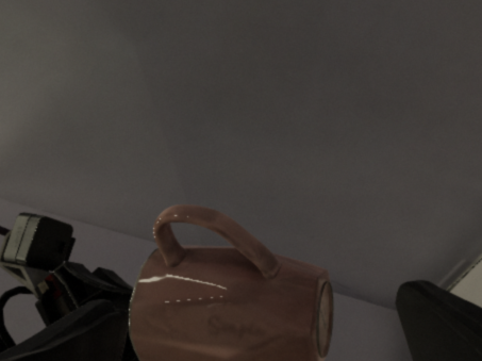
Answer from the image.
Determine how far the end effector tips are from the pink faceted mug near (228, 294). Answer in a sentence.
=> The straight-line distance between the gripper tips and the pink faceted mug near (228, 294) is 13.7 cm.
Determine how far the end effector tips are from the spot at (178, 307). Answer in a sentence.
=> The straight-line distance between the gripper tips and the spot at (178, 307) is 15.3 cm.
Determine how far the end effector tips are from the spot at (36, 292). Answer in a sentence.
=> The straight-line distance between the gripper tips and the spot at (36, 292) is 28.5 cm.
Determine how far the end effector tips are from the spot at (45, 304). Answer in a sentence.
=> The straight-line distance between the gripper tips and the spot at (45, 304) is 28.7 cm.
